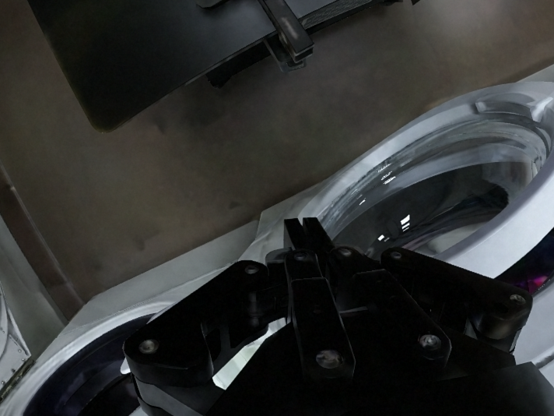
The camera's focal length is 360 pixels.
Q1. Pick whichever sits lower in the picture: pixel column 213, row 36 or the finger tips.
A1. the finger tips

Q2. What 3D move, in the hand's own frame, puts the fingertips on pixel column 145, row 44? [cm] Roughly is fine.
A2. left by 10 / up by 11 / forward by 16

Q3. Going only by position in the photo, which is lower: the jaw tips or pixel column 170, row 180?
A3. the jaw tips

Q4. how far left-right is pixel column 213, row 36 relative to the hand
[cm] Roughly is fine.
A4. left by 4

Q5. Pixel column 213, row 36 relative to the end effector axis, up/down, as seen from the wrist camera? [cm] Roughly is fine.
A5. up by 11

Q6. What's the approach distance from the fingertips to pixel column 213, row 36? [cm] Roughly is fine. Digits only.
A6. 15

